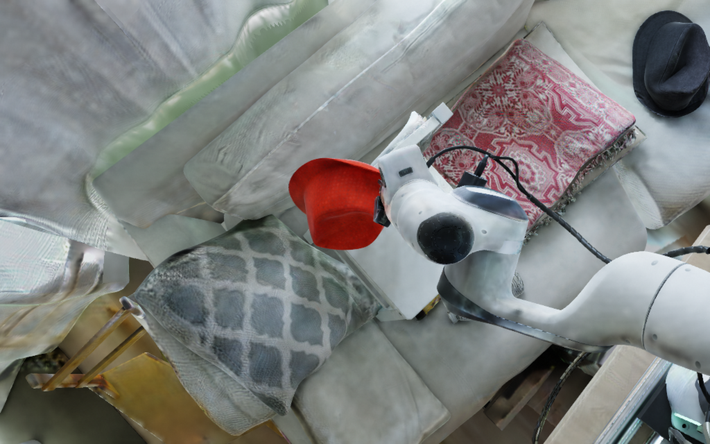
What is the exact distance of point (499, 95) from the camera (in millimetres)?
1688

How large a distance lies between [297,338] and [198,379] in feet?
0.804

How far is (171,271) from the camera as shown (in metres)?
1.499

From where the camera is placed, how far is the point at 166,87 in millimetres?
1434

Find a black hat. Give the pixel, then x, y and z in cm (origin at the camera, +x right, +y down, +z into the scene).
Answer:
(681, 43), at (79.6, -43.6, 168.2)

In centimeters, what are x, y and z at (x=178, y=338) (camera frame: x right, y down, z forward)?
(-38.1, 25.2, 148.6)

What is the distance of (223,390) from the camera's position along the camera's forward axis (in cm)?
151.3

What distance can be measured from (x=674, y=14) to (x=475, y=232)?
124.9 cm

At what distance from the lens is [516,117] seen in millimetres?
1689

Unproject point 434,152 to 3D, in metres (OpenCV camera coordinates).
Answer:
(0.193, -0.168, 1.679)

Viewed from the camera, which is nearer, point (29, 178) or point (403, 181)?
point (403, 181)

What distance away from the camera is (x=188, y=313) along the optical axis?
4.808 ft

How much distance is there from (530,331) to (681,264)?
20.4 centimetres

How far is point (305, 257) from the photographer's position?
162.0 centimetres

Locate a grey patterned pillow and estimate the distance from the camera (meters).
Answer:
(286, 294), 1.511 meters

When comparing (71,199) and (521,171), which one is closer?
(71,199)

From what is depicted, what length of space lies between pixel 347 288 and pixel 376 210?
0.518 m

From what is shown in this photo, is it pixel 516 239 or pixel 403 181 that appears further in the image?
pixel 403 181

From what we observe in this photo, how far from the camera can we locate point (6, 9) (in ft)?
2.807
